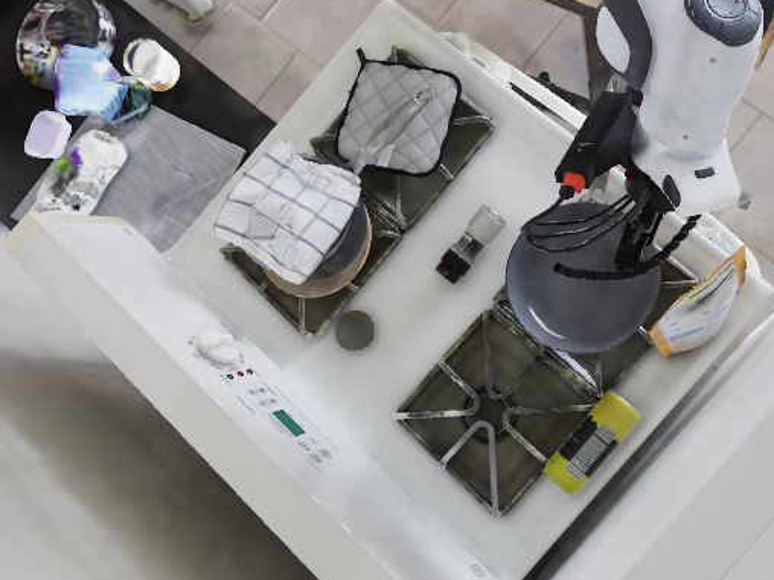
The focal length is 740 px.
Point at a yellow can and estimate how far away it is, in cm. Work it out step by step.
Location: (614, 420)
Edges: (555, 485), (627, 402)
Span in pixels = √((627 − 555)² + (485 − 402)²) = 110 px
Real span ≈ 14.5 cm
Distance from the camera = focal length × real span / span in pixels = 740 × 14.5 / 110 = 97.5 cm
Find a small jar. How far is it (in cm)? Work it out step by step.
Location: (153, 63)
Edges: (138, 80), (164, 49)
Span in pixels = √((164 − 138)² + (80 − 49)²) = 40 px
Real span ≈ 7.6 cm
Distance from the camera = focal length × real span / span in pixels = 740 × 7.6 / 40 = 140.6 cm
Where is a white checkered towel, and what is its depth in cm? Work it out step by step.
Location: (287, 188)
Edges: (239, 175), (336, 237)
Span in pixels = √((336 − 239)² + (237 − 175)²) = 115 px
Real span ≈ 15.2 cm
Distance from the camera = focal length × real span / span in pixels = 740 × 15.2 / 115 = 97.8 cm
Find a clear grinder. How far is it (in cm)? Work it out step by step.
Location: (486, 229)
Edges: (460, 256), (496, 212)
Span in pixels = √((496 − 460)² + (256 − 212)²) = 57 px
Real span ≈ 8.1 cm
Distance from the camera = focal length × real span / span in pixels = 740 × 8.1 / 57 = 105.2 cm
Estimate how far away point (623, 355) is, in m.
1.05
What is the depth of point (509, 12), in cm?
213.4
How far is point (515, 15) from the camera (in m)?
2.13
